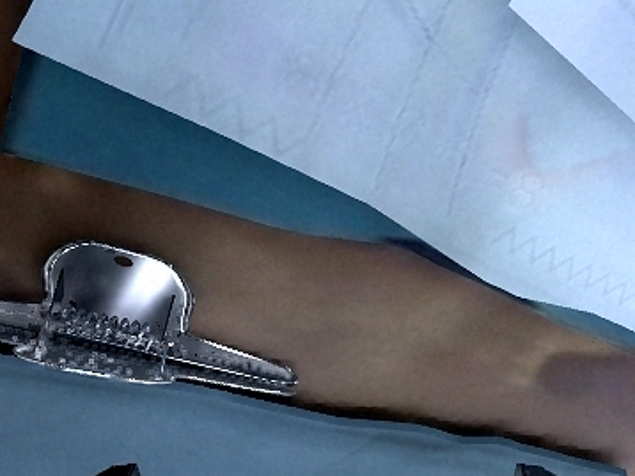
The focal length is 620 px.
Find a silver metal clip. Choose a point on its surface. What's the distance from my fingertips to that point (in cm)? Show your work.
Where the fingertips would meet: pixel (331, 471), depth ≈ 13.3 cm
Silver metal clip: pixel (133, 306), depth ≈ 22.2 cm
Forward = object depth - fingertip depth = 22.2 - 13.3 = 8.9 cm
Right of the fingertips ≈ -7.7 cm
Down from the fingertips ≈ -3.4 cm
Distance = sqrt(forward^2 + right^2 + down^2) = sqrt(8.9^2 + (-7.7)^2 + (-3.4)^2) = 12.2 cm
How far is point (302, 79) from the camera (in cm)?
13.5
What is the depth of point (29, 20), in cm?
11.6
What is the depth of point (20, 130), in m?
0.158
